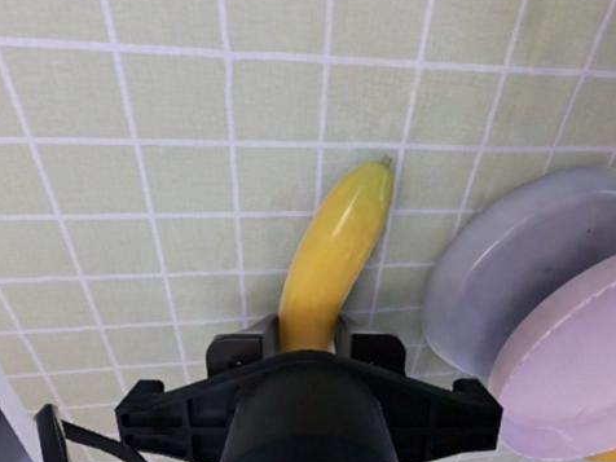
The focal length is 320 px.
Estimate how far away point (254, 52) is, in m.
0.150
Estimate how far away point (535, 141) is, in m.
0.190
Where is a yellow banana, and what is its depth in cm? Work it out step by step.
Position in the image: (307, 302)
Endpoints: (301, 241), (363, 265)
Size in the image = √((363 - 301)² + (265 - 241)²) = 66 px
True size ≈ 3.5 cm
Distance = focal length · true size / size in the image = 320 · 3.5 / 66 = 17.0 cm
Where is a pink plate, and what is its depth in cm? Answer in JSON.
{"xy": [614, 330], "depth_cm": 20.4}
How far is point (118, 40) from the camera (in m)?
0.141
